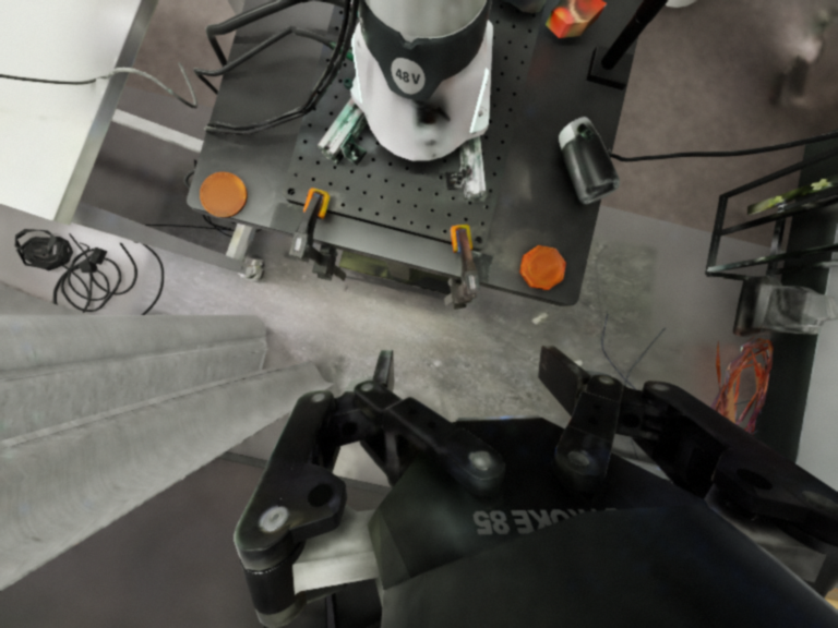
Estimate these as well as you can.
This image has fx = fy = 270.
Relative to my fingers, the round orange coaster at (232,195) is on my left.
Between pixel (343,234) and pixel (511,113), the end-of-arm tool is nearest to pixel (343,234).
The round orange coaster at (232,195) is at a depth of 0.395 meters.
Straight-line range from the fingertips to the octagonal orange coaster at (542,267): 0.294 meters.
The forward offset of pixel (429,113) from the gripper's fingertips along the gripper's pointing direction is 0.188 meters.
The planar move that aligns the end effector with pixel (429,113) is 0.013 meters to the left and 0.198 meters up.
